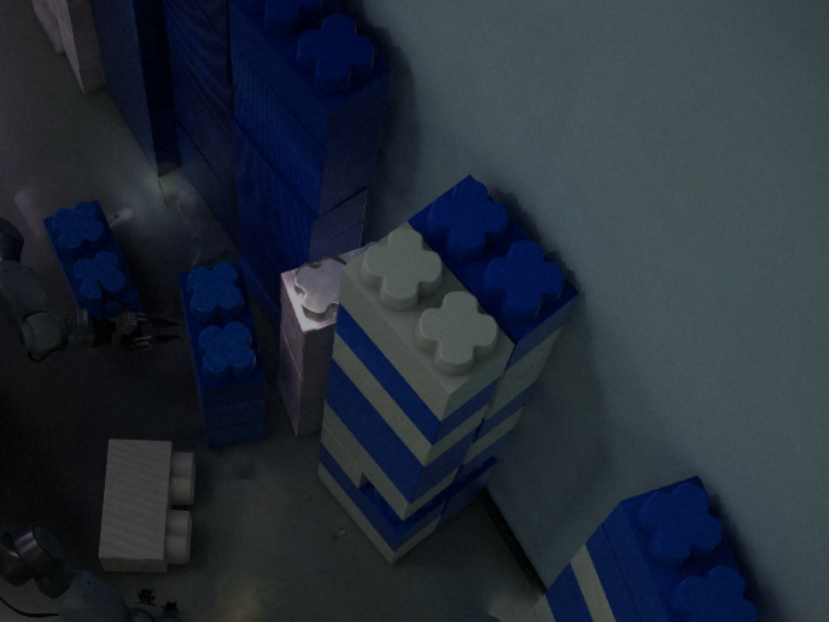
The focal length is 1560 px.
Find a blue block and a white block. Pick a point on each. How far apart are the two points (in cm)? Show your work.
Blue block: at (239, 361), depth: about 353.9 cm
White block: at (155, 482), depth: about 379.4 cm
Gap across the image: about 38.3 cm
Depth gap = 379.4 - 353.9 = 25.5 cm
Distance = sqrt(gap across the image^2 + depth gap^2) = sqrt(38.3^2 + 25.5^2) = 46.0 cm
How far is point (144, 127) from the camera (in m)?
4.070
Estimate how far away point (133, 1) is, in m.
3.454
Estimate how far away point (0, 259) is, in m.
3.561
